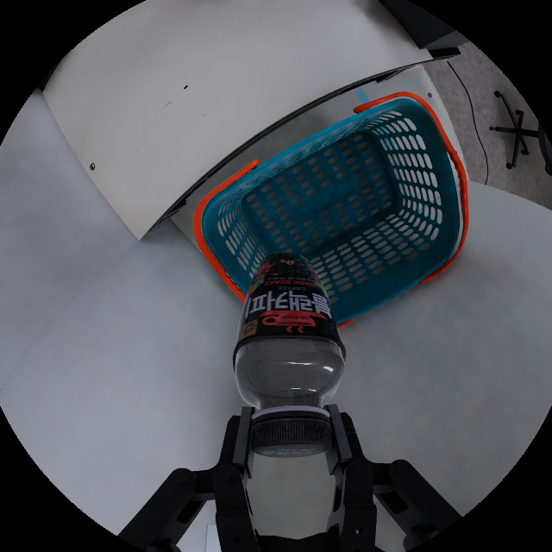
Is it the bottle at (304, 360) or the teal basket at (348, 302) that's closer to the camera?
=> The bottle is closest.
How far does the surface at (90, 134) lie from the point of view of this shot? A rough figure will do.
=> 20 cm from the camera.
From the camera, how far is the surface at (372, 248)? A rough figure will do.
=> I'd say 37 cm.
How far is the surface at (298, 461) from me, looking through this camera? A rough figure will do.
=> The depth is 19 cm.
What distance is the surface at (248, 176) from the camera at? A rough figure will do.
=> The camera is 20 cm from the surface at (248, 176).
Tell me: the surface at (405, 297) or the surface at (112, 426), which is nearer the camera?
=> That would be the surface at (112, 426).
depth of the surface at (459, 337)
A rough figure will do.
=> I'd estimate 18 cm.
